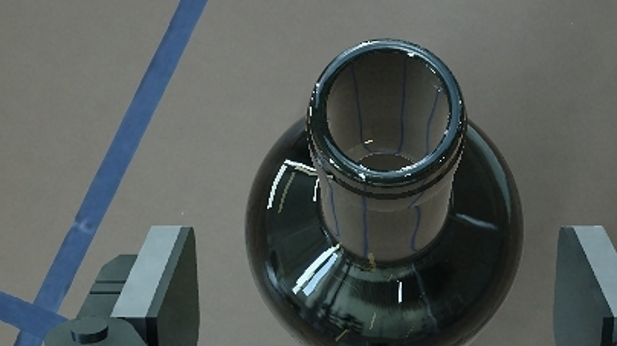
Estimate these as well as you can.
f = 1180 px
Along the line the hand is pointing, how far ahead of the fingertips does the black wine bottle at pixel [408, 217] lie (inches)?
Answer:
I'd say 1.1 in.
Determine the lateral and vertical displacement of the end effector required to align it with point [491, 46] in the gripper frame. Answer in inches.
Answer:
Shift 1.9 in right and 1.1 in down.
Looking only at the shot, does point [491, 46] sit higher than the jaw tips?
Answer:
Yes.
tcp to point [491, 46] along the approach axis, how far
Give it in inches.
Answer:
It's 10.9 in.
